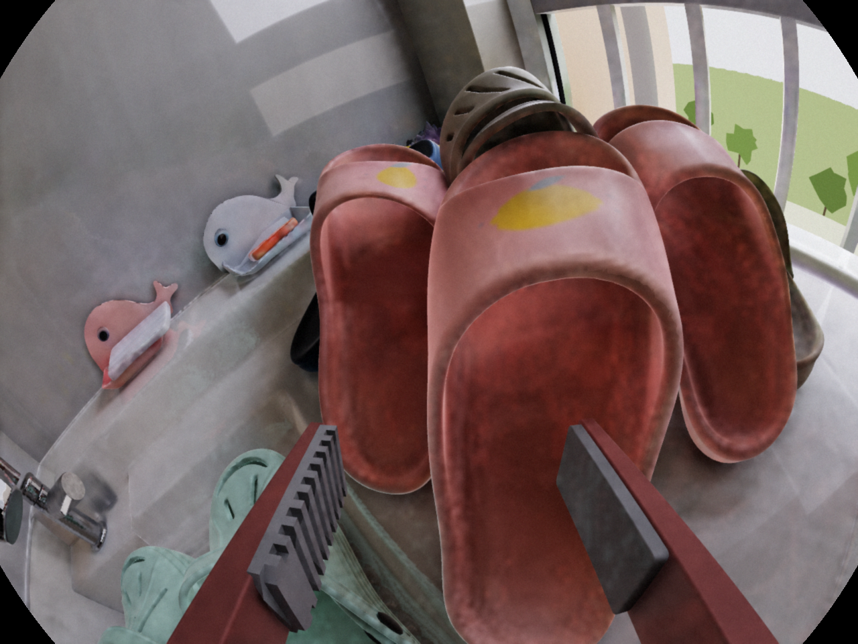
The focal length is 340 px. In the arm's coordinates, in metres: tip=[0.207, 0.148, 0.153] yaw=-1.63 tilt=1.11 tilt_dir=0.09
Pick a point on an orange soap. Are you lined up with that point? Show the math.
Orange soap: at (273, 238)
Spot straight below the gripper: (495, 524)
Error right in the picture ~ -0.209 m
Error up in the picture ~ 0.303 m
Picture right, in the arm's axes = (cos(yaw), sin(yaw)) = (cos(-1.63), sin(-1.63)) = (-0.059, -0.998)
Picture up, in the arm's axes = (-sin(yaw), cos(yaw)) = (0.998, -0.059)
Move = error right * picture right + error up * picture up = -0.209 * (-0.059, -0.998) + 0.303 * (0.998, -0.059) = (0.315, 0.191) m
Goal = tip + move = (0.207, 0.148) + (0.315, 0.191) = (0.522, 0.339) m
Length of the move = sqrt(0.315**2 + 0.191**2) = 0.368 m
Lined up (within 0.02 m)? 0.368 >= 0.02, so no
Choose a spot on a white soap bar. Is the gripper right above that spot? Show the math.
White soap bar: at (121, 355)
Spot straight below the gripper: (495, 524)
Error right in the picture ~ -0.406 m
Error up in the picture ~ 0.155 m
Picture right, in the arm's axes = (cos(yaw), sin(yaw)) = (cos(-1.63), sin(-1.63)) = (-0.059, -0.998)
Picture up, in the arm's axes = (-sin(yaw), cos(yaw)) = (0.998, -0.059)
Move = error right * picture right + error up * picture up = -0.406 * (-0.059, -0.998) + 0.155 * (0.998, -0.059) = (0.179, 0.396) m
Goal = tip + move = (0.207, 0.148) + (0.179, 0.396) = (0.386, 0.544) m
Length of the move = sqrt(0.179**2 + 0.396**2) = 0.435 m
Lined up (within 0.02 m)? 0.435 >= 0.02, so no
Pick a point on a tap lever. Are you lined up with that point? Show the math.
Tap lever: at (80, 484)
Spot straight below the gripper: (495, 524)
Error right in the picture ~ -0.423 m
Error up in the picture ~ -0.006 m, after correcting for the viewing angle (in raw pixels, the point is above the landing spot)
Picture right, in the arm's axes = (cos(yaw), sin(yaw)) = (cos(-1.63), sin(-1.63)) = (-0.059, -0.998)
Picture up, in the arm's axes = (-sin(yaw), cos(yaw)) = (0.998, -0.059)
Move = error right * picture right + error up * picture up = -0.423 * (-0.059, -0.998) + (-0.006) * (0.998, -0.059) = (0.019, 0.423) m
Goal = tip + move = (0.207, 0.148) + (0.019, 0.423) = (0.226, 0.571) m
Length of the move = sqrt(0.019**2 + 0.423**2) = 0.423 m
Lined up (within 0.02 m)? 0.423 >= 0.02, so no
